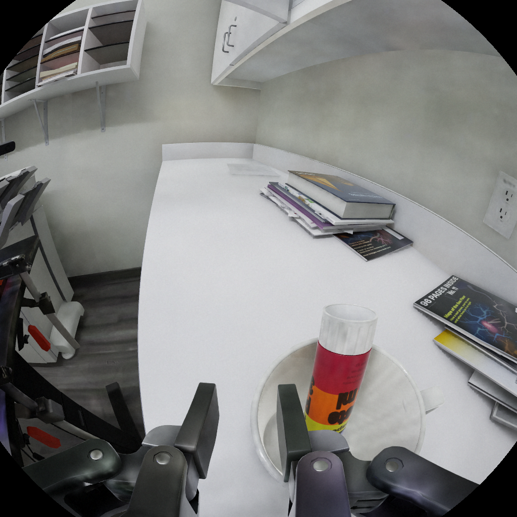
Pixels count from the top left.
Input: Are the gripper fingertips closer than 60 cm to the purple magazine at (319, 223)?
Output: yep
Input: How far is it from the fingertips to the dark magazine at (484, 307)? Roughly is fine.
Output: 41 cm
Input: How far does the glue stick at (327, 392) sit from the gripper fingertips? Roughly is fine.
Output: 4 cm
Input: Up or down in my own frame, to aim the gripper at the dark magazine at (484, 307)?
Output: down
